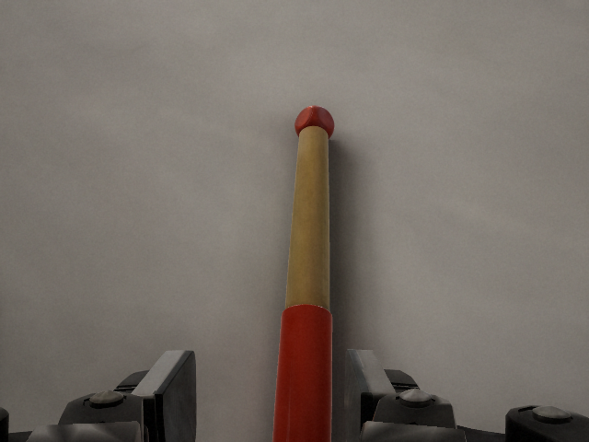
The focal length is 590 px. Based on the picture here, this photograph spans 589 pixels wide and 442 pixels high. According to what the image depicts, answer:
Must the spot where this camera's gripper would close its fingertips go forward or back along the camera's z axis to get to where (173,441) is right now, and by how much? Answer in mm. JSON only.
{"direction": "back", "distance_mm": 29}

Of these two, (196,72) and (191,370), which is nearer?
(191,370)

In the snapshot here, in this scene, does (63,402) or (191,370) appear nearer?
(191,370)

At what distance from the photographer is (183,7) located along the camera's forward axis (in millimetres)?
283

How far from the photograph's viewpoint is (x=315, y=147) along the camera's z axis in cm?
21.1

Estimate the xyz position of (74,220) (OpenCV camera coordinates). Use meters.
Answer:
(-0.079, 0.000, 0.211)

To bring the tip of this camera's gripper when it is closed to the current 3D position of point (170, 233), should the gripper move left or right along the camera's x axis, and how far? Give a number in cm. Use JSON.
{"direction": "left", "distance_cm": 3.8}

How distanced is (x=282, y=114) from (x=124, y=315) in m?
0.103

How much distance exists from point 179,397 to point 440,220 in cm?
12.2

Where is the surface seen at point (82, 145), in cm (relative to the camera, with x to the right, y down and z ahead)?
(-8.4, -3.0, 23.2)

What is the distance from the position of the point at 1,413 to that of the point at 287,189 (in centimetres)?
14.2

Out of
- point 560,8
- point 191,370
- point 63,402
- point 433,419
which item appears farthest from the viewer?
point 560,8

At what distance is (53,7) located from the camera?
0.937 ft

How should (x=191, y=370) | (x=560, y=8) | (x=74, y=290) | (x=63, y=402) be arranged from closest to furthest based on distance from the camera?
(x=191, y=370)
(x=63, y=402)
(x=74, y=290)
(x=560, y=8)

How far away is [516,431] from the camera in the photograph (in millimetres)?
85

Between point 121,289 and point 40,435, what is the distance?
0.129 metres

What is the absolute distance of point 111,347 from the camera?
0.600ft

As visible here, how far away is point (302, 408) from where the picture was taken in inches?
6.08

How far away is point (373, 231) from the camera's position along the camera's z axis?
20.6 centimetres

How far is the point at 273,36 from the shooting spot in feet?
0.884

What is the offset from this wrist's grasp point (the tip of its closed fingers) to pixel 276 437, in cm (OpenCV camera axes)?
(0.1, 1.5, 1.4)

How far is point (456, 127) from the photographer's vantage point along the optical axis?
9.21 inches

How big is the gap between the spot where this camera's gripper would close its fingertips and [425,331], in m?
0.065

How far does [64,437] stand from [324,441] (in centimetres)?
9.6

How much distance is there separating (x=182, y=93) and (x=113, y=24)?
6.1 centimetres

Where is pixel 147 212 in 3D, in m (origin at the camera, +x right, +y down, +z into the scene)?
(-0.053, -0.003, 0.213)

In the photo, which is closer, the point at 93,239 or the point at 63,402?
the point at 63,402
